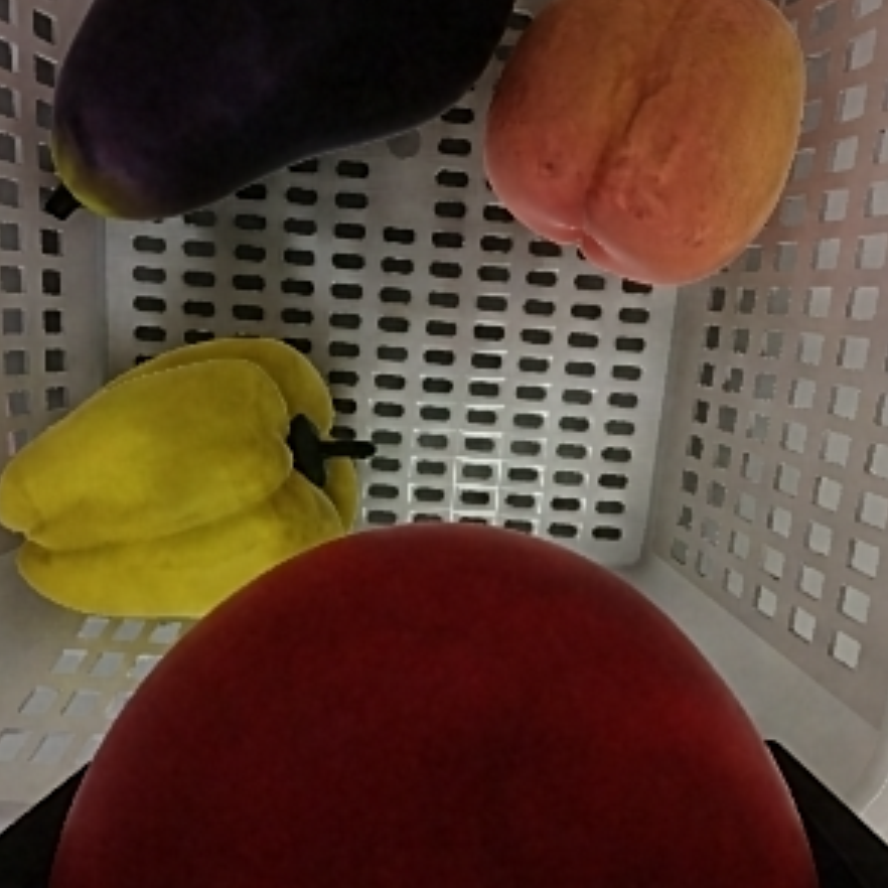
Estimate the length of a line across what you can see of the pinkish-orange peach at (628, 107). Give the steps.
Actual size: about 7.1 cm
Opposite edges: (507, 58), (787, 173)
Apparent size = sqrt((787 - 507)^2 + (173 - 58)^2) = 303 px
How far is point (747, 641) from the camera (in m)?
0.197
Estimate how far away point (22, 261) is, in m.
0.197
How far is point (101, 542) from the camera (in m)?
0.175
